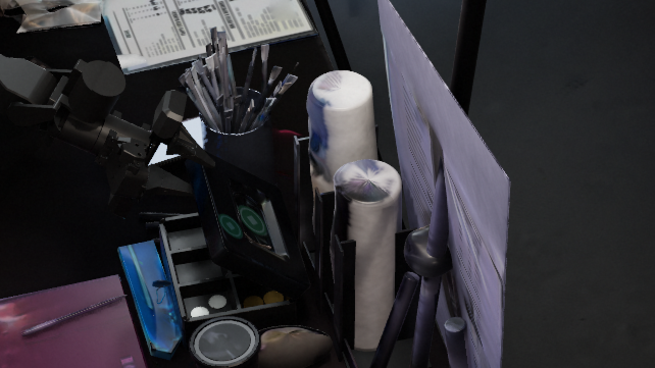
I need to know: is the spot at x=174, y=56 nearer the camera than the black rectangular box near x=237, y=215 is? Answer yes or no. no
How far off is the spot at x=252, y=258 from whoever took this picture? roughly 7.5ft
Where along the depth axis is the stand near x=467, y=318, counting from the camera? roughly 6.7ft
